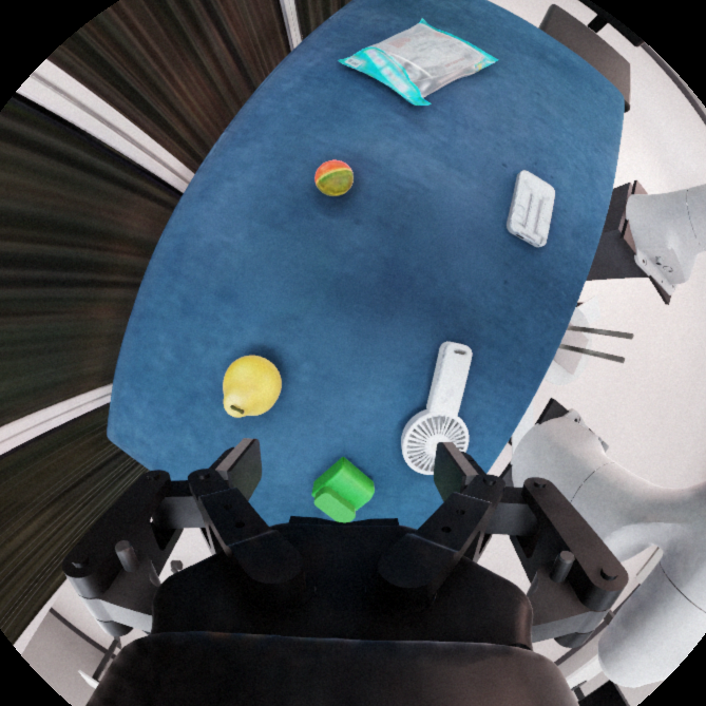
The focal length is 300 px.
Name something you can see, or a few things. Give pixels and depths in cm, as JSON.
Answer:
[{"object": "white handheld fan", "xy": [433, 428], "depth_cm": 38.7}, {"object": "white rectangular slab", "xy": [537, 195], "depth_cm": 34.4}, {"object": "green block", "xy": [338, 503], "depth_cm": 36.0}, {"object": "yellow pear", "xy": [247, 376], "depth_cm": 32.2}]

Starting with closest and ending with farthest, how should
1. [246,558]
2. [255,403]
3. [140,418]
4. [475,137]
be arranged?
[246,558], [255,403], [475,137], [140,418]

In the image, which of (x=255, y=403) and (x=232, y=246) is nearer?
(x=255, y=403)

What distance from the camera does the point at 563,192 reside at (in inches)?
14.10

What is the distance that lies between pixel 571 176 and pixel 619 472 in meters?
0.455

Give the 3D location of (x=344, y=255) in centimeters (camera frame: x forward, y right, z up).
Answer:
(37.1, -1.1, 12.3)

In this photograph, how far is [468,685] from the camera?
1.3cm

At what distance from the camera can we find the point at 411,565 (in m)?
0.047

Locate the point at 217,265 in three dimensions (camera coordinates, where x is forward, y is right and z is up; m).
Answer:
(0.368, -0.181, 0.119)

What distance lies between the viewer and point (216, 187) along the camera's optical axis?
352 millimetres

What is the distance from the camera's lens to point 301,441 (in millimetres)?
402

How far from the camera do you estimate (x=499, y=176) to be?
1.169 ft

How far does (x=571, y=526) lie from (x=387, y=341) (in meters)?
0.333

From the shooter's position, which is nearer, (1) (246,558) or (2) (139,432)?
(1) (246,558)

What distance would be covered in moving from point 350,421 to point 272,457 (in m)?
0.126

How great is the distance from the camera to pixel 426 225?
367 millimetres

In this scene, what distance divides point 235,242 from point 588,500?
21.54 inches

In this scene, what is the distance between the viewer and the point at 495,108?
338 millimetres
